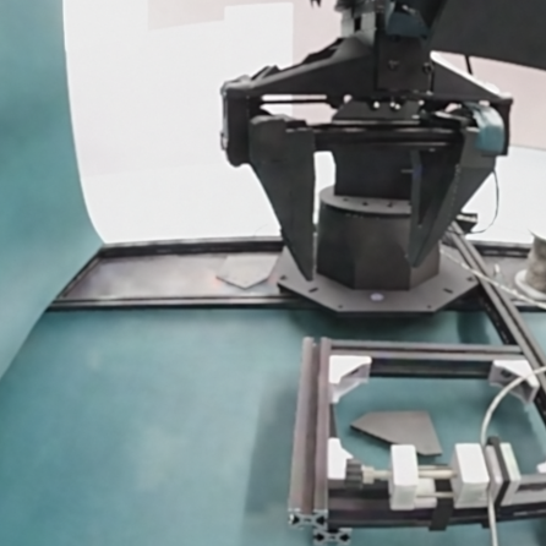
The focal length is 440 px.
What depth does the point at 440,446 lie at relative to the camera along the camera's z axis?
0.267 meters

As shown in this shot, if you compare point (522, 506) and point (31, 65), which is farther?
point (31, 65)

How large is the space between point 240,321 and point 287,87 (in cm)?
28.8

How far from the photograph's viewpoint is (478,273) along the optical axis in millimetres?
401

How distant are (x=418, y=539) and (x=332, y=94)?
235mm

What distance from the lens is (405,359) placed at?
0.294 meters

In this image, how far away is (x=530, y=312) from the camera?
40.7 cm

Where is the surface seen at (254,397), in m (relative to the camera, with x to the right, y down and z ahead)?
(-0.016, 0.097, 0.333)

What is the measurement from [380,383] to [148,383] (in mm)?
196

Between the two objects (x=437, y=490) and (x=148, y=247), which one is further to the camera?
(x=148, y=247)

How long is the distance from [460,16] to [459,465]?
0.616ft

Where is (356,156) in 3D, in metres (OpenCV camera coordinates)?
(0.075, -0.111, 0.395)

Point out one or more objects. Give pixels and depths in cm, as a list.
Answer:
- plate (249, 277): 52.8 cm

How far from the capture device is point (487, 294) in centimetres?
37.7

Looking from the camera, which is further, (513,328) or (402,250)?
(402,250)

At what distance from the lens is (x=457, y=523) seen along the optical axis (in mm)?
188

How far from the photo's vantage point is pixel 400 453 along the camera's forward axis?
193mm

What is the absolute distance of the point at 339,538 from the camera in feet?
0.670
